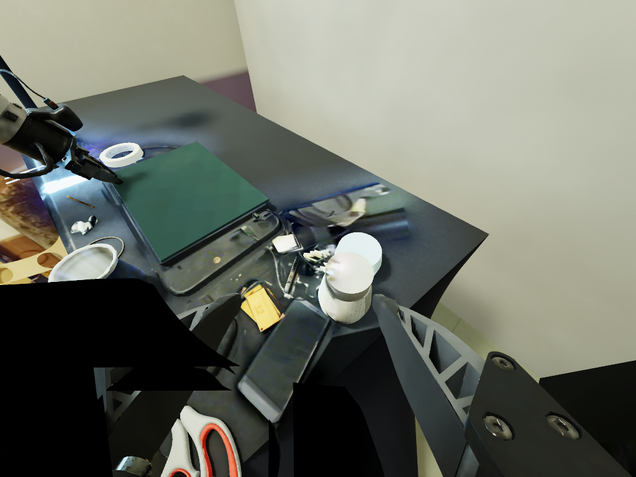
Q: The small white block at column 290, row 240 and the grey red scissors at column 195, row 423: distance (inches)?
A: 12.2 inches.
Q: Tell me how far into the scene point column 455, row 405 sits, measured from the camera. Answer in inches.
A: 2.4 inches.
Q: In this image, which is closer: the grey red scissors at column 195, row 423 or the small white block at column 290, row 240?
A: The grey red scissors.
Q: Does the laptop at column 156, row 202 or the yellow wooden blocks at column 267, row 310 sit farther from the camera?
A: The laptop.
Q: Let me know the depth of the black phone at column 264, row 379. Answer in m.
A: 0.311 meters.
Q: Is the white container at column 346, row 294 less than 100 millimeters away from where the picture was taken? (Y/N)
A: N.
